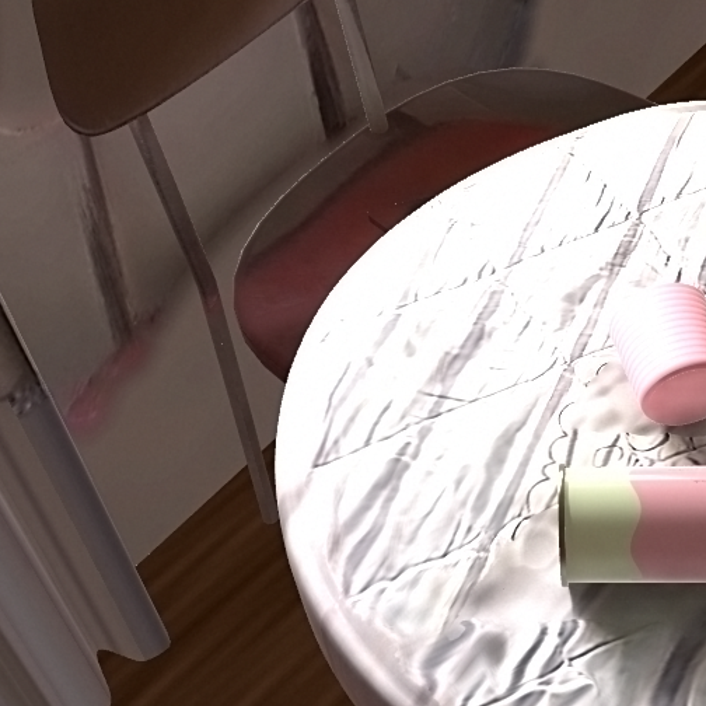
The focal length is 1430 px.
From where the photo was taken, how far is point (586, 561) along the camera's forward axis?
29.59 inches

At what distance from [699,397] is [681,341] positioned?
0.038 metres

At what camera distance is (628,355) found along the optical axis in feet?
2.772

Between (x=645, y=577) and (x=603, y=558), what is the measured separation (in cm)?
2.7

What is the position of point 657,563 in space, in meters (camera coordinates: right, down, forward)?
(0.161, 0.111, 0.746)

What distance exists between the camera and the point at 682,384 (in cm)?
82.4

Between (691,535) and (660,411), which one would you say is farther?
(660,411)

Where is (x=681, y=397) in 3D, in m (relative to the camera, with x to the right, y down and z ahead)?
(0.193, 0.026, 0.833)

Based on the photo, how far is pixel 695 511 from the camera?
2.423 feet

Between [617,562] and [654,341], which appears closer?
[617,562]

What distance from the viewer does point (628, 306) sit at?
2.799 feet

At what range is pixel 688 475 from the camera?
754 mm

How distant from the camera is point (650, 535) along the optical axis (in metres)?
0.741

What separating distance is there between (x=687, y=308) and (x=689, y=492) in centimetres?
13.8

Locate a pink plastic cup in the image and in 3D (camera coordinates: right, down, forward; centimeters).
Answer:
[682, 350], at (19.0, -0.1, 81.8)

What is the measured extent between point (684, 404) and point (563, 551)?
0.144 metres

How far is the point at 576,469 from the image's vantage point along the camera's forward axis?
2.535ft
